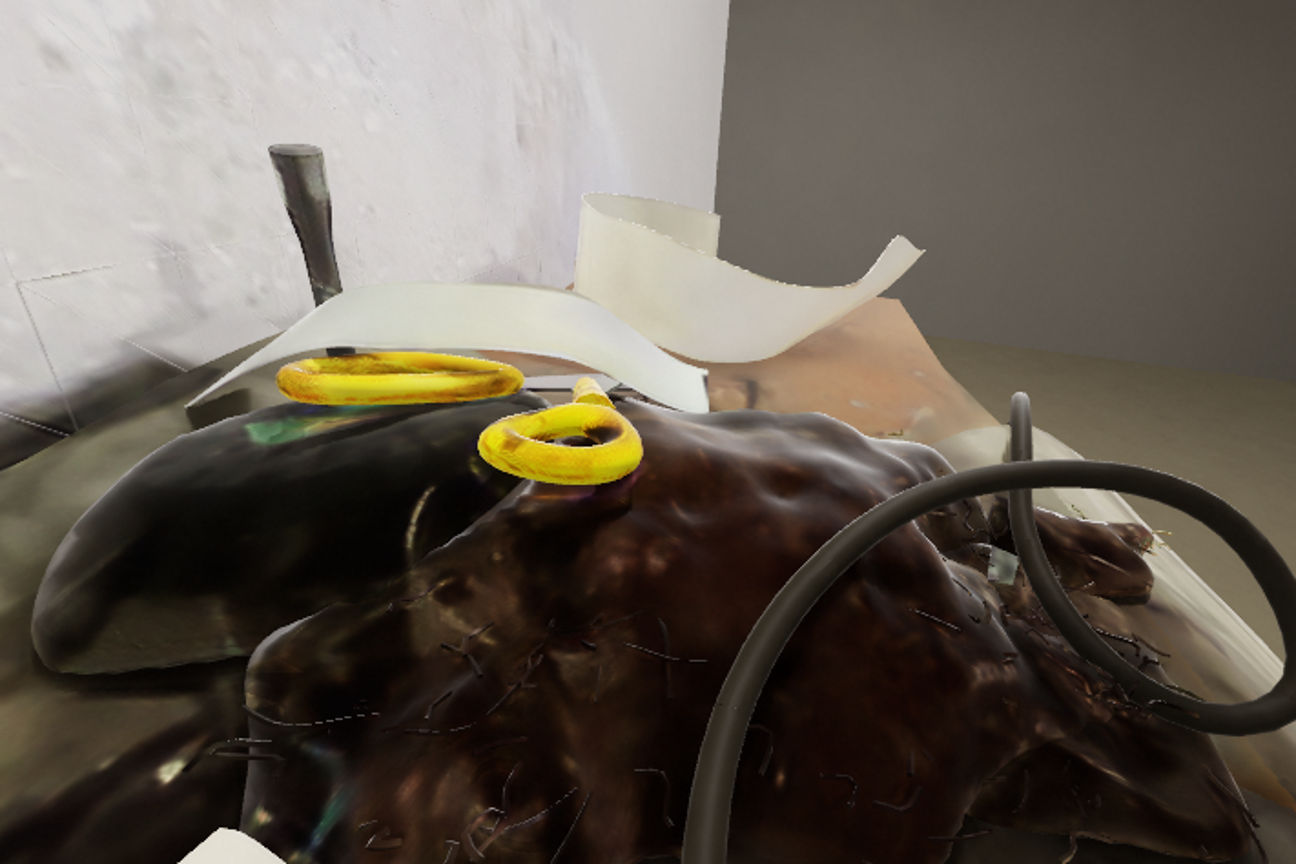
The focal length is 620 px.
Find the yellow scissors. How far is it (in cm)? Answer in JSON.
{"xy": [613, 458], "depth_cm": 17.3}
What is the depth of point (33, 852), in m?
0.129
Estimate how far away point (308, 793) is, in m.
0.128
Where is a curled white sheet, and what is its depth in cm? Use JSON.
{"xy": [627, 265], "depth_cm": 42.4}
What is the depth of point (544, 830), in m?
0.126
